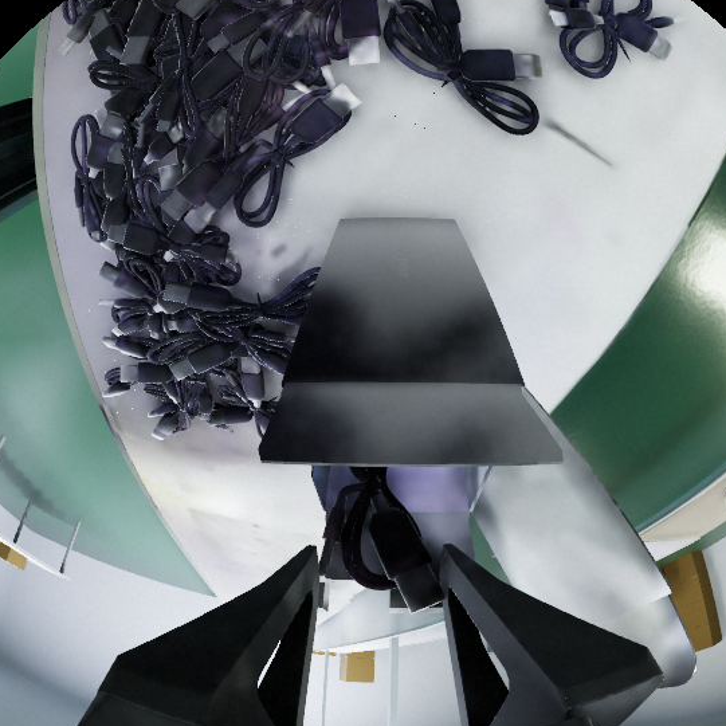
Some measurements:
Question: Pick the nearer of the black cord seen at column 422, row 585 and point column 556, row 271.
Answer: The black cord seen at column 422, row 585, by the look of it.

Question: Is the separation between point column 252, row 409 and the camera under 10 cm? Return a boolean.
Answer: False

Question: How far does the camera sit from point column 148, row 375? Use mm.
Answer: The camera is 218 mm from point column 148, row 375.

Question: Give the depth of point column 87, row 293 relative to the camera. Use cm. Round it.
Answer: About 20 cm.

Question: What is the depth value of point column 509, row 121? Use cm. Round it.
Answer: Close to 13 cm.

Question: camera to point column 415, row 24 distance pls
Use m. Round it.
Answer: Estimated at 0.10 m.

